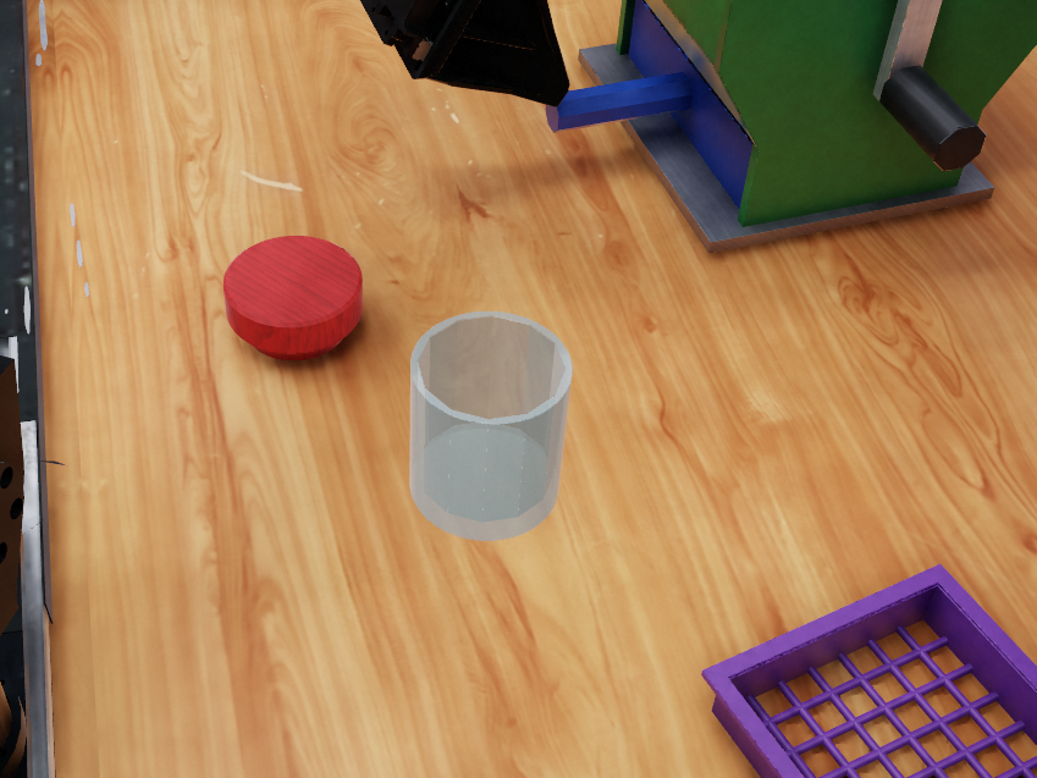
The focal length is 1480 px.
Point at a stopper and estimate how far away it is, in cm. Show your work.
Position in the image: (292, 298)
Edges: (225, 298), (362, 298)
Apparent size = 362 - 225 = 137 px
True size ≈ 5.8 cm
Distance from the camera = focal length · true size / apparent size = 1480 · 5.8 / 137 = 62.7 cm
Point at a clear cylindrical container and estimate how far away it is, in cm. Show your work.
Position in the image: (478, 403)
Edges: (489, 540), (492, 311)
Apparent size = √((492 - 489)² + (540 - 311)²) = 229 px
True size ≈ 8.8 cm
Distance from the camera = focal length · true size / apparent size = 1480 · 8.8 / 229 = 56.9 cm
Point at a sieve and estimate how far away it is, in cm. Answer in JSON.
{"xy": [820, 635], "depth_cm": 51.4}
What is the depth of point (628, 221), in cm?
71.0
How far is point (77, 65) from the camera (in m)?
0.802
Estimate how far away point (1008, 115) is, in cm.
77.4
